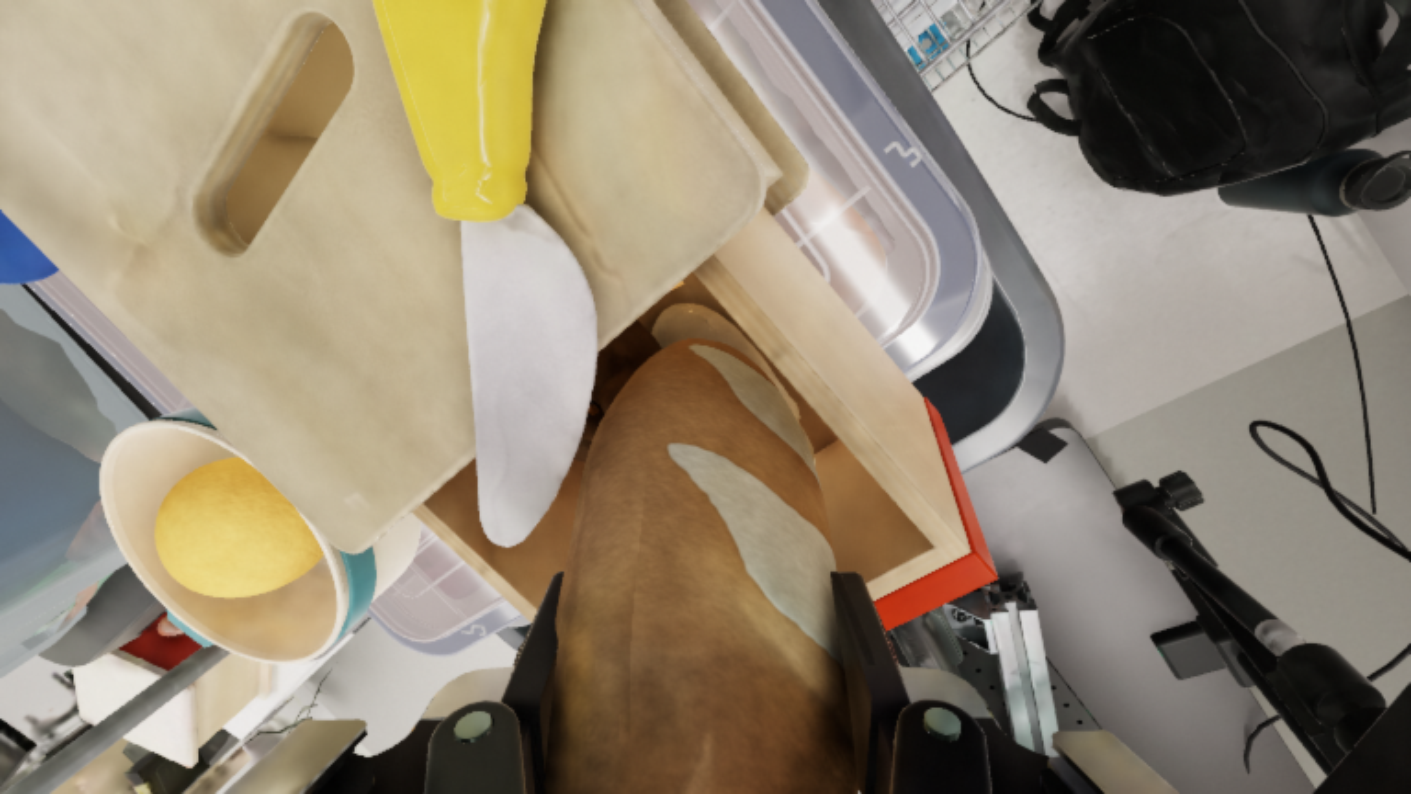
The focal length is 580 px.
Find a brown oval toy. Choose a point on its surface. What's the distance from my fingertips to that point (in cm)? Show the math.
Where the fingertips would meet: pixel (706, 602), depth ≈ 13.1 cm
Brown oval toy: pixel (700, 543), depth ≈ 10.3 cm
Forward = object depth - fingertip depth = 10.3 - 13.1 = -2.8 cm
Right of the fingertips ≈ -0.1 cm
Down from the fingertips ≈ -2.0 cm
Straight-line distance = sqrt(forward^2 + right^2 + down^2) = sqrt((-2.8)^2 + (-0.1)^2 + (-2.0)^2) = 3.4 cm
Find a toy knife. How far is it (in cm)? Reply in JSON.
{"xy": [485, 164], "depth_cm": 9.5}
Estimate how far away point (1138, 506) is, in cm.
42.6
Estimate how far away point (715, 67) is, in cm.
18.4
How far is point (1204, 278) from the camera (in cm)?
105.8
